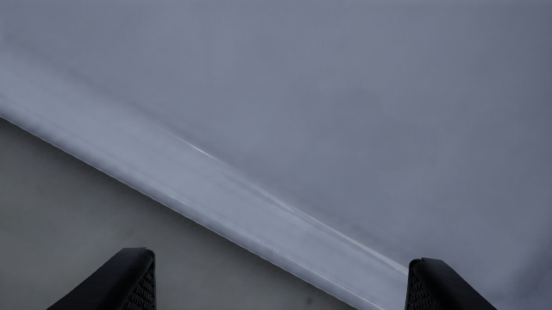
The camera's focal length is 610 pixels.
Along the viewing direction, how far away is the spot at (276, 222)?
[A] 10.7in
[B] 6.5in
[B]
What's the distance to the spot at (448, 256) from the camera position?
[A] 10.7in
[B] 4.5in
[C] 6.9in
[C]
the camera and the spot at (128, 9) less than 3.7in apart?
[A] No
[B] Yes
[A]
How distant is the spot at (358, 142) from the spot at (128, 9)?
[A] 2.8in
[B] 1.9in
[A]
